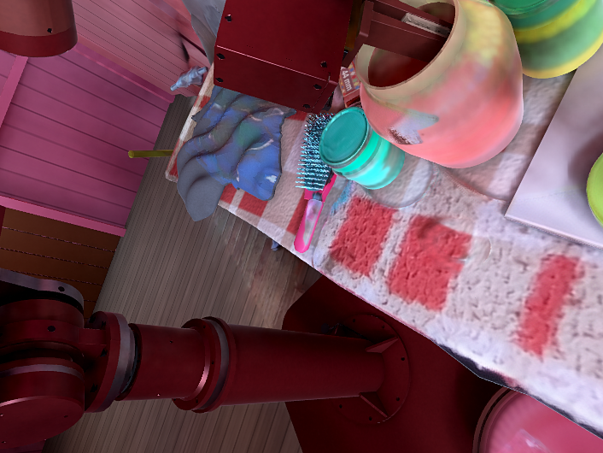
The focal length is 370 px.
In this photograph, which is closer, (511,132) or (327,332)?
(511,132)

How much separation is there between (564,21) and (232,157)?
43.1cm

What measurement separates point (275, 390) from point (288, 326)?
0.495m

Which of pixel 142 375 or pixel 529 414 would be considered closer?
pixel 142 375

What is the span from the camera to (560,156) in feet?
0.940

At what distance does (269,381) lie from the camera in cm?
61.9

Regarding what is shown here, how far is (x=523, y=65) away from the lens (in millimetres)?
310

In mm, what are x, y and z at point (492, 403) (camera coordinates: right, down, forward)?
(329, 306, 645)

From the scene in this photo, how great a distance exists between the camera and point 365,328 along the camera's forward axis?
3.077 ft

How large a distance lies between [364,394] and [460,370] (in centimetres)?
21.3

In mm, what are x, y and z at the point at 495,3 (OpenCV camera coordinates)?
(142, -162, 272)

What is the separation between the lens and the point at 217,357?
1.795 ft

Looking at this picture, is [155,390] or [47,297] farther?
[155,390]

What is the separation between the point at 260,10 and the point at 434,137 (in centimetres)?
14.4

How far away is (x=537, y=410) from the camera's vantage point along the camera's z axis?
59.5 cm

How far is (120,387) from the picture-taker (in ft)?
1.487

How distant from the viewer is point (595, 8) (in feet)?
0.854
